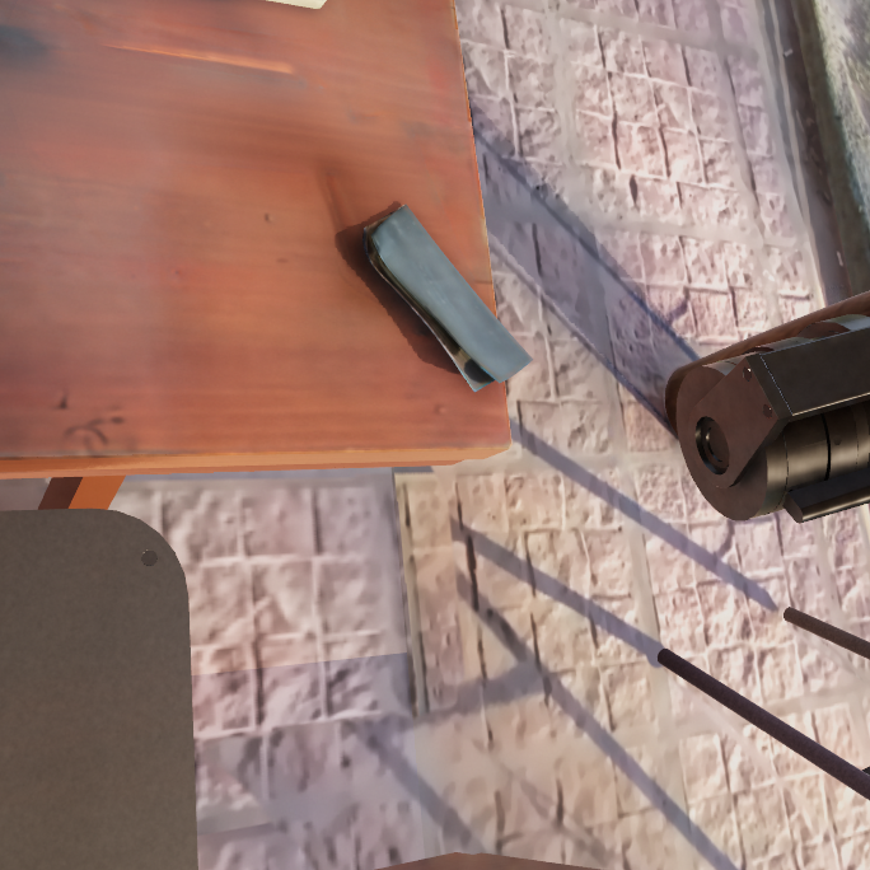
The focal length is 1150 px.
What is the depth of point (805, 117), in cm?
223.4
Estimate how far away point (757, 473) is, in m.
0.452
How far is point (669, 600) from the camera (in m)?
1.706
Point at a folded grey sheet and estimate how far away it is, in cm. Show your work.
Pixel: (396, 244)
Opposite edges: (377, 220), (507, 380)
Apparent size = √((507 - 377)² + (380 - 220)²) = 206 px
Actual size ≈ 12.9 cm
Depth = focal length · actual size / apparent size = 1150 · 12.9 / 206 = 72.0 cm
